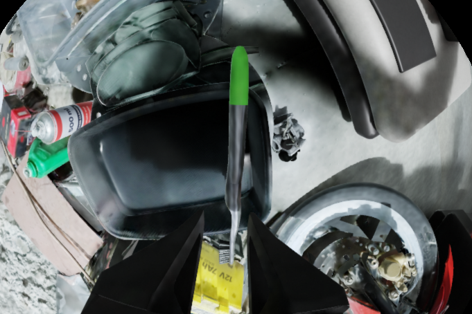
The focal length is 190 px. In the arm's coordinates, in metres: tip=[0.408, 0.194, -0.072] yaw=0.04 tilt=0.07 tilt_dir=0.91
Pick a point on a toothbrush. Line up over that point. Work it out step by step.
Toothbrush: at (234, 158)
Spot straight below the gripper: (226, 200)
Error right in the image ≈ 0.004 m
Error up in the image ≈ 0.034 m
Image right, in the arm's axes = (cos(yaw), sin(yaw)) = (cos(0.04), sin(0.04)) = (0.999, 0.040)
Image up, in the arm's axes = (-sin(yaw), cos(yaw)) = (-0.040, 0.999)
Move = error right × image right + error up × image up = 0.004 × (0.999, 0.040) + 0.034 × (-0.040, 0.999) = (0.003, 0.034) m
Target = tip + move = (0.408, 0.194) + (0.003, 0.034) = (0.411, 0.228) m
Length of the move = √(0.003² + 0.034²) = 0.034 m
Lined up before moving (within 0.02 m)? 0.034 ≥ 0.02, so no
